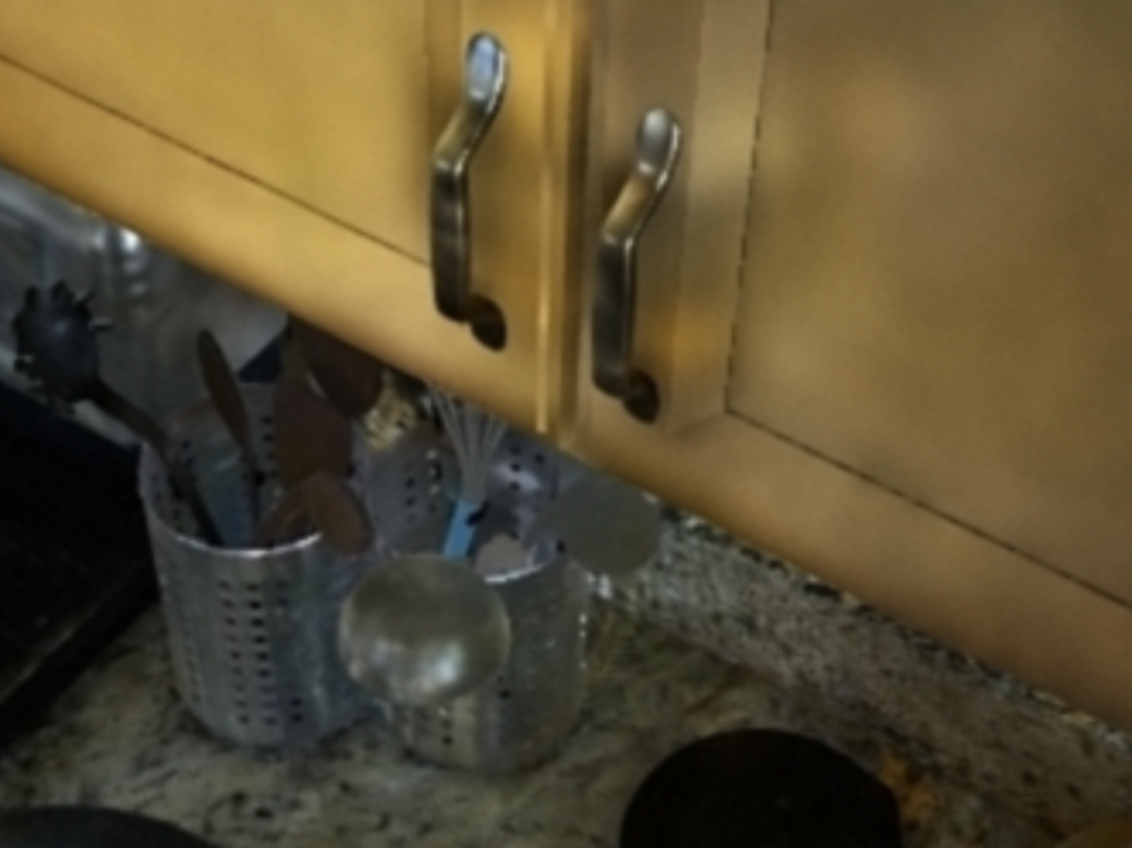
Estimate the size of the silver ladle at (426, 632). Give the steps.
True span: about 8.1 cm
Opposite edges: (339, 632), (509, 632)
Span in pixels = 509 - 339 = 170 px
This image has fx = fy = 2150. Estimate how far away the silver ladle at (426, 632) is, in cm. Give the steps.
Distance = focal length * true span / span in pixels = 2150 * 8.1 / 170 = 102.4 cm
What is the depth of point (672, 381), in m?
0.677
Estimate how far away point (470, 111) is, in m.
0.631
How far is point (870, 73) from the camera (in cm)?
56.5
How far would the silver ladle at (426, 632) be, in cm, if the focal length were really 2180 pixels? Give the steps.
Distance = focal length * true span / span in pixels = 2180 * 8.1 / 170 = 103.9 cm
